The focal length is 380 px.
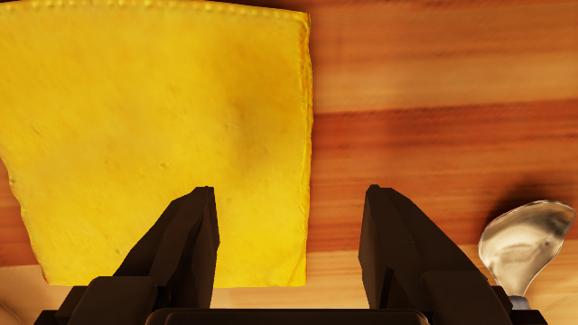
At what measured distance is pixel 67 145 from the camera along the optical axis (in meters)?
0.120

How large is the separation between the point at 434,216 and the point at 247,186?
0.072 m

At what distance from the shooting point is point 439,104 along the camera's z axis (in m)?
0.121

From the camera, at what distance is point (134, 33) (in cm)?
10.4

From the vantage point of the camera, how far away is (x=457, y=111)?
12.2cm

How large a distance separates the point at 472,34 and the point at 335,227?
0.261 feet

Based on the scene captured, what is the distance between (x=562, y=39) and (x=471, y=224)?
69mm

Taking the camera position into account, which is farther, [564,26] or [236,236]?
[236,236]

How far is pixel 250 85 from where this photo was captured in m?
0.111

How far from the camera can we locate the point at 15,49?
106mm

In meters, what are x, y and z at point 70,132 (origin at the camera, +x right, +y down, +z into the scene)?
(-0.067, -0.009, 0.117)

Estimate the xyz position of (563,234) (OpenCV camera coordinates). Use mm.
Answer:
(102, 27, 141)

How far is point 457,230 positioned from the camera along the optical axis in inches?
5.77

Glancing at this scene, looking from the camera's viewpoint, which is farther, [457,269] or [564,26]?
[564,26]

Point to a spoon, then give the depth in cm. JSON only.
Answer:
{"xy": [526, 235], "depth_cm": 14.5}

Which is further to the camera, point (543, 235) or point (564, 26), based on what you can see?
point (543, 235)

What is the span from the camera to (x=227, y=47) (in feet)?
0.343

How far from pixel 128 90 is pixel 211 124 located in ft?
0.084
